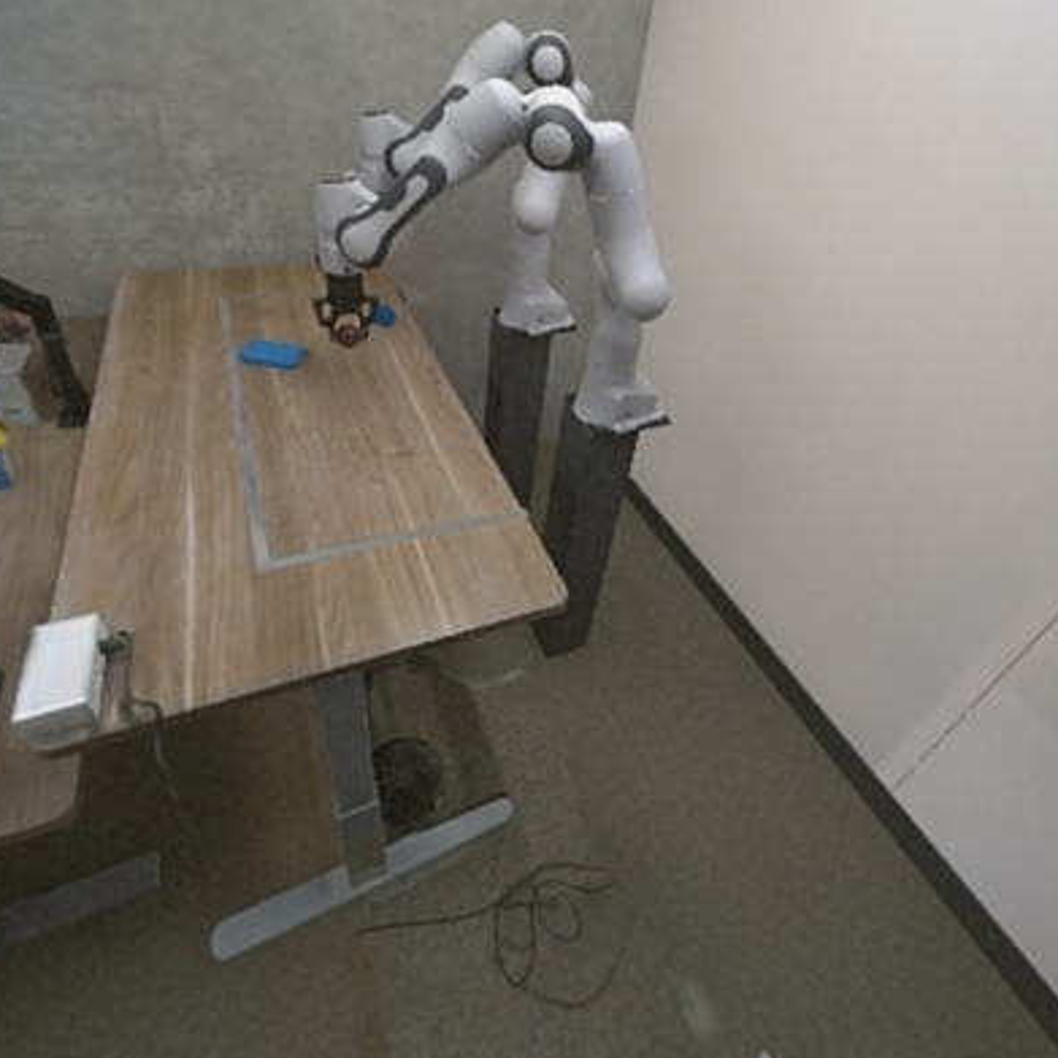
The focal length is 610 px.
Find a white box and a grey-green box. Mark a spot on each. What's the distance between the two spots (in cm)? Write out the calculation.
White box: pixel (55, 683), depth ~ 74.6 cm
Grey-green box: pixel (9, 388), depth ~ 131.4 cm
Offset across the image ~ 70.8 cm
Depth offset = 131.4 - 74.6 = 56.8 cm
Straight-line distance = sqrt(offset across the image**2 + depth offset**2) = sqrt(70.8**2 + 56.8**2) = 90.8 cm
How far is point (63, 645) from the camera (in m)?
0.785
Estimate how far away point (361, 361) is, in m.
1.523
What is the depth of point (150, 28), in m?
1.487
